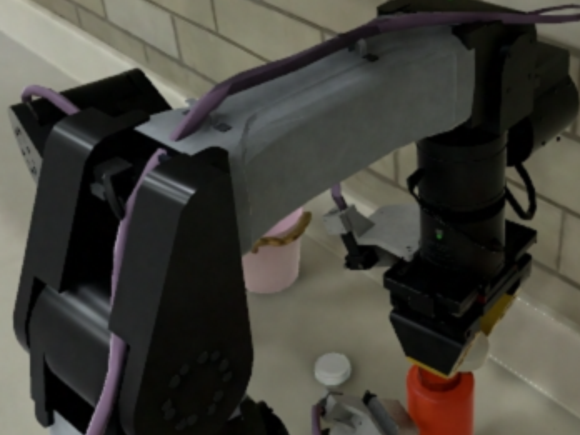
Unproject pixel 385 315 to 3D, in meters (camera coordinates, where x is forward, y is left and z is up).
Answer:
(0.936, -0.106, -0.108)

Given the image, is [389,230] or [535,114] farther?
[389,230]

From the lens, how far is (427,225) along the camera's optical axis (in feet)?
1.80

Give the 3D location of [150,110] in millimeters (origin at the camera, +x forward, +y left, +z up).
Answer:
(580, 92, 71)

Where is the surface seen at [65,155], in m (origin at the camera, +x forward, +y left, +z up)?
(0.365, 0.092, 0.026)

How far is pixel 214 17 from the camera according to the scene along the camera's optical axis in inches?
41.45

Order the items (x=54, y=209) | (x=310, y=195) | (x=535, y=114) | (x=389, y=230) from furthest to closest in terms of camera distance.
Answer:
(x=389, y=230)
(x=535, y=114)
(x=310, y=195)
(x=54, y=209)

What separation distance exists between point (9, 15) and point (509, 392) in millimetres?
1224

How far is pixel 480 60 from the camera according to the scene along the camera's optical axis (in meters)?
0.45

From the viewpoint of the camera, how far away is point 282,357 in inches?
35.57

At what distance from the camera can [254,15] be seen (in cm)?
97.6

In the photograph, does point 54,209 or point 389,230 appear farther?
point 389,230

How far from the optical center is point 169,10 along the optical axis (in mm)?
1143

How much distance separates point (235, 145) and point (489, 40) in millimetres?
172

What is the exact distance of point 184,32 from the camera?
1.14 metres

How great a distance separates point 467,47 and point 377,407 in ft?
1.04

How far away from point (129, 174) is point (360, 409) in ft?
1.16

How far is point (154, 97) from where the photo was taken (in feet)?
1.94

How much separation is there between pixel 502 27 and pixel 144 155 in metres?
0.21

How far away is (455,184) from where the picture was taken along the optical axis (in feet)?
1.69

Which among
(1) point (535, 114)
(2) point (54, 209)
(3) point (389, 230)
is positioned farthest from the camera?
(3) point (389, 230)

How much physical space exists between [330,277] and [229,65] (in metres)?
0.30
